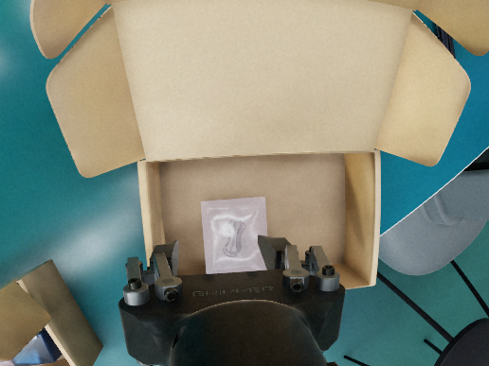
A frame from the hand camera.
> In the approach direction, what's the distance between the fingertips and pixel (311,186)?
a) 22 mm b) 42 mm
a
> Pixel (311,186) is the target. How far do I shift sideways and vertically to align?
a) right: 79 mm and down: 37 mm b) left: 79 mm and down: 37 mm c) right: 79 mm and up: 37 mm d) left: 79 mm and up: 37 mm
c
